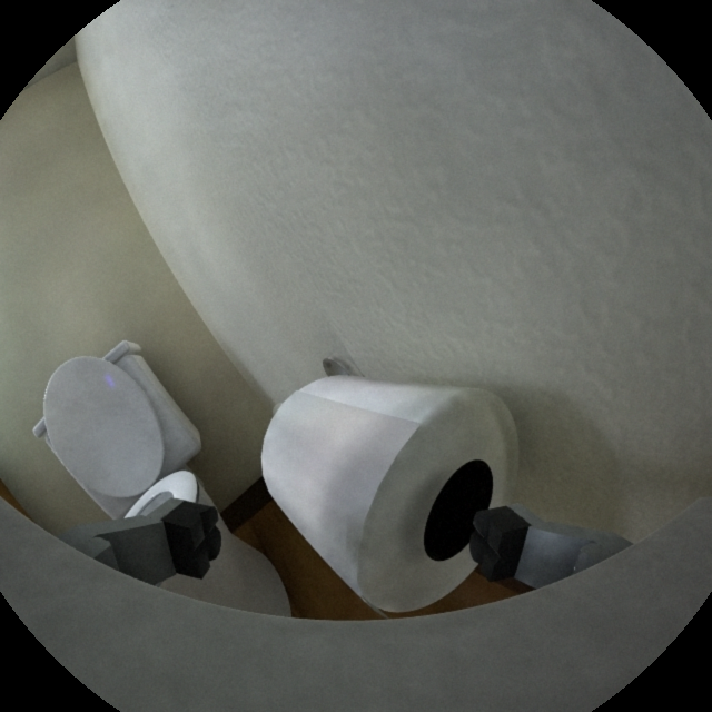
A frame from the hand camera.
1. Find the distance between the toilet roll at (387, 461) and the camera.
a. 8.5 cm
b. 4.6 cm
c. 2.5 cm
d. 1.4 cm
a
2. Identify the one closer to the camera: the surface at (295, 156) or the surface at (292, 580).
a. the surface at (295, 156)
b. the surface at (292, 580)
a
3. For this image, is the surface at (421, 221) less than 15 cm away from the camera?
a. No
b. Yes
b
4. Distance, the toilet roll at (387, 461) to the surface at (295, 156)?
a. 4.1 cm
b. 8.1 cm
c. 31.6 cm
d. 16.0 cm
d
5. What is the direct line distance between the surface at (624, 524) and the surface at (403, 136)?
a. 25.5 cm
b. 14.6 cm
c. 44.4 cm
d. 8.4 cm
a
